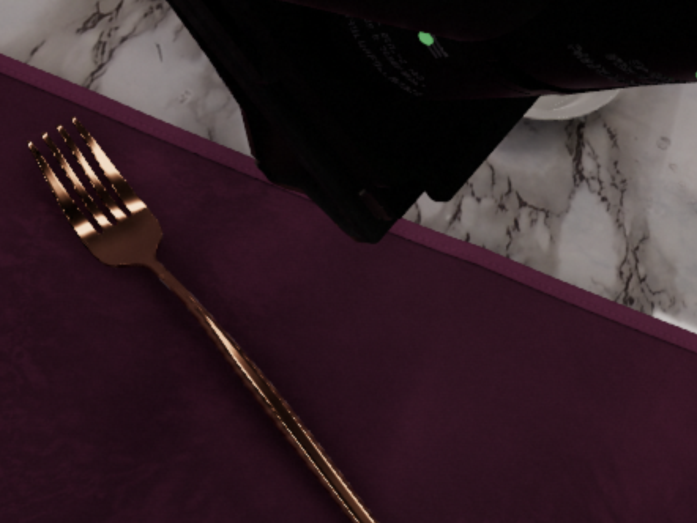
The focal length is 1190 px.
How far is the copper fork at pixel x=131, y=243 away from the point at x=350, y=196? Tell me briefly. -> About 14.6 centimeters, straight-line.
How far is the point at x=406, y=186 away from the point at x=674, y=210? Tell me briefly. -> About 22.6 centimeters, straight-line.
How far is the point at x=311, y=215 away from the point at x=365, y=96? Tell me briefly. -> About 17.2 centimeters, straight-line.
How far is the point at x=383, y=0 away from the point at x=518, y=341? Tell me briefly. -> About 28.2 centimeters, straight-line.
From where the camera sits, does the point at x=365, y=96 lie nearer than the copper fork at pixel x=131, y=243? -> yes
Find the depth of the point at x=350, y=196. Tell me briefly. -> Somewhere near 29.5 centimeters.
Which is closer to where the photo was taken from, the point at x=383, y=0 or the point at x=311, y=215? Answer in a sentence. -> The point at x=383, y=0 is nearer.
